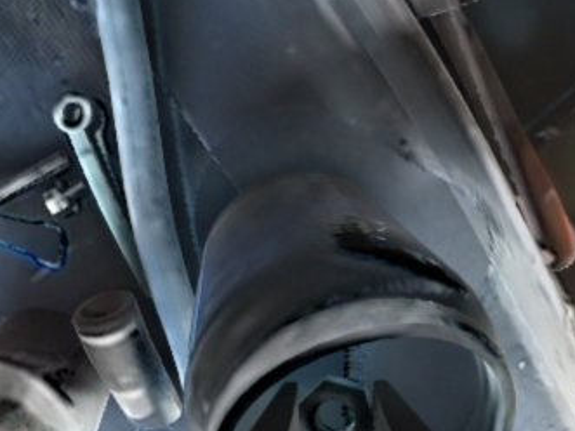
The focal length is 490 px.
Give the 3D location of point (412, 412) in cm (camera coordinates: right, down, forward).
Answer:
(2.2, 3.6, 8.2)

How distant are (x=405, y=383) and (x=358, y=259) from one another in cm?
8.3

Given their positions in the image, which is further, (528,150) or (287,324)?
(528,150)

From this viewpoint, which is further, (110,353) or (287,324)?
(110,353)

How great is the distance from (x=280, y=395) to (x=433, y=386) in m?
0.078

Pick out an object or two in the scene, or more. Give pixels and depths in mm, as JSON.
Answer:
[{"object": "large socket", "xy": [30, 388], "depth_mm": 161}, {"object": "nut", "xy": [358, 393], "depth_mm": 100}, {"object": "long metal bar", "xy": [172, 278], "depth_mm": 188}]

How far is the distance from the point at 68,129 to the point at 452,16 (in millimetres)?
152

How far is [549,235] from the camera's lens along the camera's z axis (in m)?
0.171

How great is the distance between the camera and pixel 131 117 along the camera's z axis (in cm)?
17.0

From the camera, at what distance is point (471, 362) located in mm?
133

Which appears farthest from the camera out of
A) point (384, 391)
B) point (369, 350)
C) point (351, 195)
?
point (369, 350)

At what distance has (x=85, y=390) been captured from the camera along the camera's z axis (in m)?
0.184

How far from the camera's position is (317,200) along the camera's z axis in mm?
150

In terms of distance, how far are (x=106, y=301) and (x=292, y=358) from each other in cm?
14.2

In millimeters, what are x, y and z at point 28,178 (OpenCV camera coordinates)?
(-108, -15, 186)

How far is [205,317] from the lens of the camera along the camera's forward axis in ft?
0.383

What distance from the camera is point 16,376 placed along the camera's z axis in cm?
16.0

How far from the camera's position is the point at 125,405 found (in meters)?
0.200
